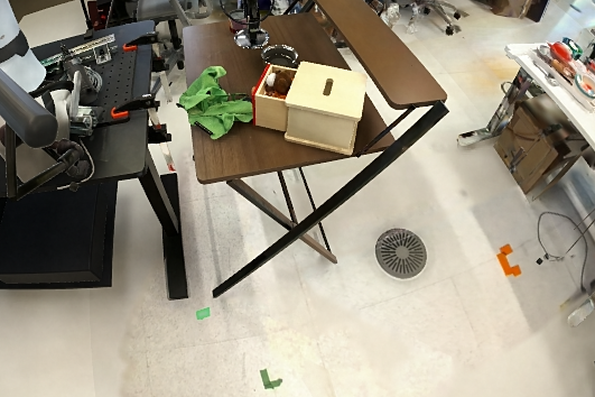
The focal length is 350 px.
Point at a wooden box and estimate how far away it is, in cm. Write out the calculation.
Location: (307, 111)
Edge pixels: (251, 89), (361, 115)
Apparent span = sqrt((361 - 251)^2 + (115 - 89)^2) = 113 px
Real span: about 23.2 cm
Distance from the camera = focal length * real span / apparent span = 350 * 23.2 / 113 = 71.9 cm
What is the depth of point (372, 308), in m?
1.17
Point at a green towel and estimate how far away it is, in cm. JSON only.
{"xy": [212, 113], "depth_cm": 78.5}
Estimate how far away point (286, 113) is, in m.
0.71
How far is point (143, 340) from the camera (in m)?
1.08
